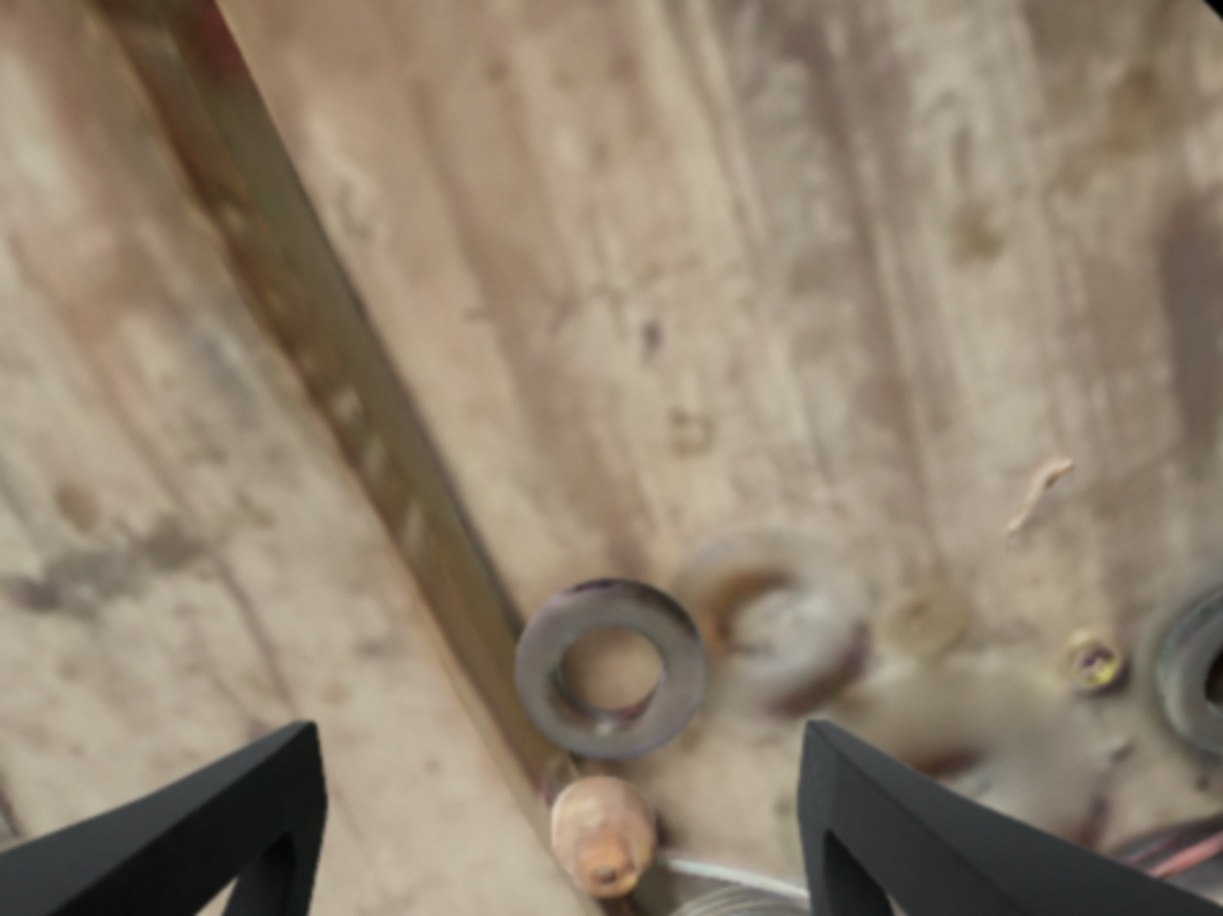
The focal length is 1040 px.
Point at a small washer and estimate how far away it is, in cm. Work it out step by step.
Position in the image: (532, 664)
Edge pixels: (516, 668), (706, 668)
Size in pixels = 706 - 516 = 190 px
Actual size ≈ 2.9 cm
Distance = focal length * actual size / size in pixels = 1040 * 2.9 / 190 = 15.9 cm
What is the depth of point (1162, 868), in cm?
16.8
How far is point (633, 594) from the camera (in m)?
0.154
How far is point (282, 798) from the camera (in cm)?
11.4
